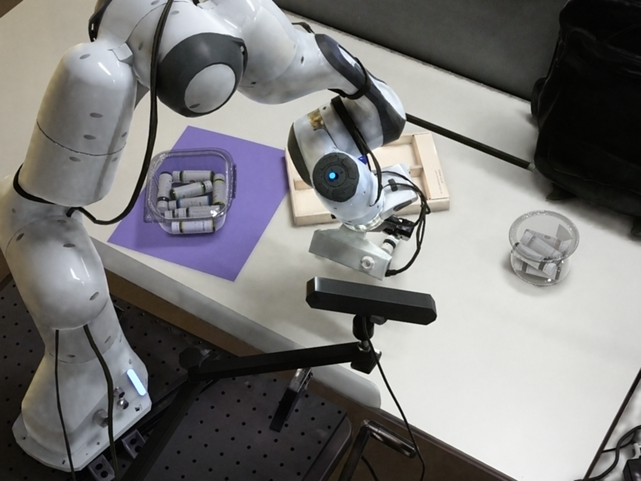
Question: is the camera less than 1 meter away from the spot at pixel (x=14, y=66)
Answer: no

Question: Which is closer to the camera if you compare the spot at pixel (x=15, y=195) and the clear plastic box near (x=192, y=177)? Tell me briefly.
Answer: Looks like the spot at pixel (x=15, y=195).

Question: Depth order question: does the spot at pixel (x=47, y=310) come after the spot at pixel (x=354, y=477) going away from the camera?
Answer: no

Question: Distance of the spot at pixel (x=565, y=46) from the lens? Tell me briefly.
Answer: The depth is 1.75 meters.

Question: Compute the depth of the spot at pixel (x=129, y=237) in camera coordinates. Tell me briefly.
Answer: It's about 1.88 meters away.

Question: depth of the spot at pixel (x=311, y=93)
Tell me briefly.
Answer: 2.11 meters, roughly.

